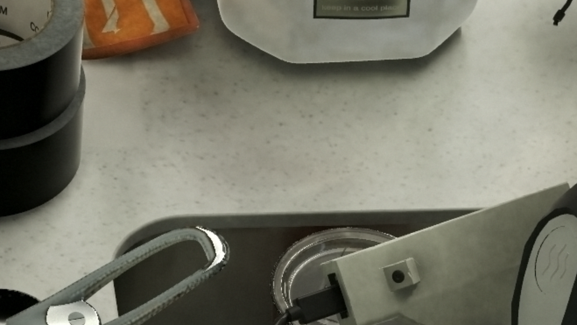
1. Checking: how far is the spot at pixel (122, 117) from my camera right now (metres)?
1.99 m
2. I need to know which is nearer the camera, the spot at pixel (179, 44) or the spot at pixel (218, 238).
the spot at pixel (218, 238)
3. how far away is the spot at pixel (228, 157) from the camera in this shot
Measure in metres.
1.98 m
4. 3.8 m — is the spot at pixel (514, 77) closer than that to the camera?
yes
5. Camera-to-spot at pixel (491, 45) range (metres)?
2.07 m
